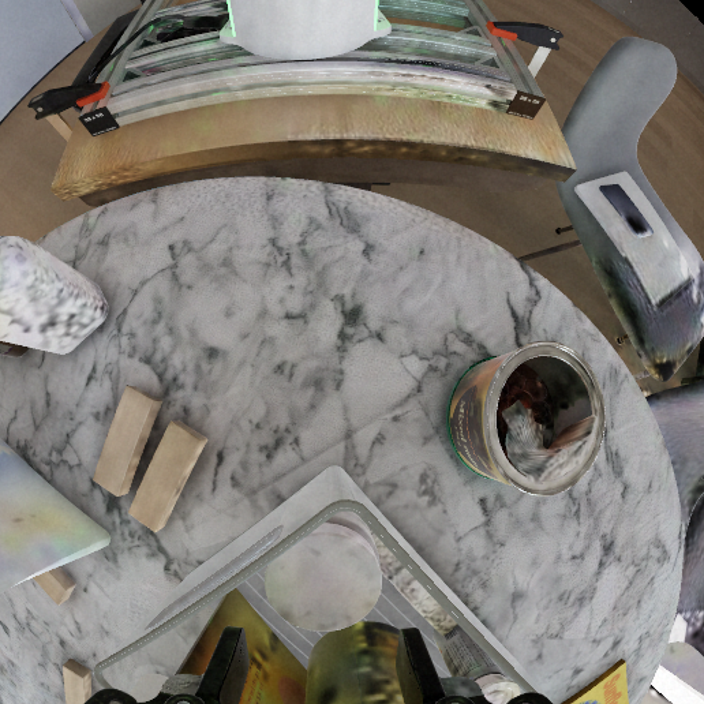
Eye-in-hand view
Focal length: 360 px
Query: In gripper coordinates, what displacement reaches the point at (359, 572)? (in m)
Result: right: 0.015; up: 0.022; forward: 0.017
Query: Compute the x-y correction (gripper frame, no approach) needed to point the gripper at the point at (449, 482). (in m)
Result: right: 0.086; up: 0.028
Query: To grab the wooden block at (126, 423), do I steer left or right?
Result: left
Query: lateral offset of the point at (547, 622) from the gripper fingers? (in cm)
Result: right: 19.0
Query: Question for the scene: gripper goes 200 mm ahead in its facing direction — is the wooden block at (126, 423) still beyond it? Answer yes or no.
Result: no
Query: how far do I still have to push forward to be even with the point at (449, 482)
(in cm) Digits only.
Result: 12.1
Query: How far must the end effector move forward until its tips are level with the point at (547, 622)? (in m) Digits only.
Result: 0.108
